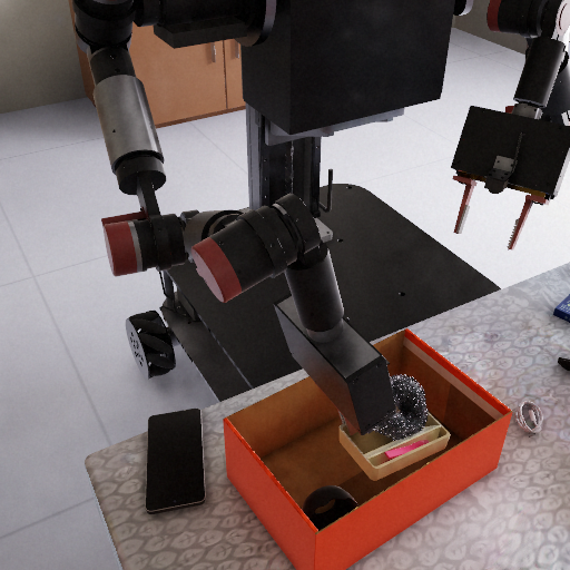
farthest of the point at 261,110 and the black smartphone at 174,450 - the point at 261,110
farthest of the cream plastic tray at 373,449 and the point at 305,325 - the cream plastic tray at 373,449
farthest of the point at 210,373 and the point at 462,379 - the point at 210,373
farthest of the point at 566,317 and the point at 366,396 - the point at 566,317
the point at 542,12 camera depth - 34.4 in
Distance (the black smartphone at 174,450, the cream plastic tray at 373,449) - 10.6 in
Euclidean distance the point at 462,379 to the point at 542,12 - 19.0 in
